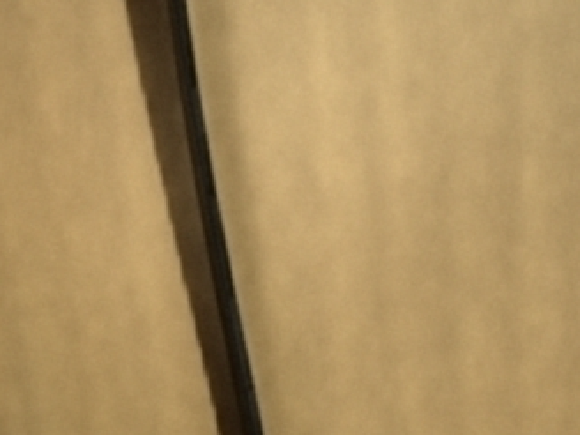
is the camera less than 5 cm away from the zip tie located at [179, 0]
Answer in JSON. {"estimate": false}
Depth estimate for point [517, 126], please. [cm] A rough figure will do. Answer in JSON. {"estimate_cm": 9}
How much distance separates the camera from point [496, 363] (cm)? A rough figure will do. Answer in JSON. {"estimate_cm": 10}
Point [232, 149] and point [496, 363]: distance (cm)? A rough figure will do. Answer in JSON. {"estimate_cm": 4}
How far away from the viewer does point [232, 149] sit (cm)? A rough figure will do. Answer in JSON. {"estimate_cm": 9}
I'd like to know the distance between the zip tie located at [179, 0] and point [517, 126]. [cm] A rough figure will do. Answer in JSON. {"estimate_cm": 3}
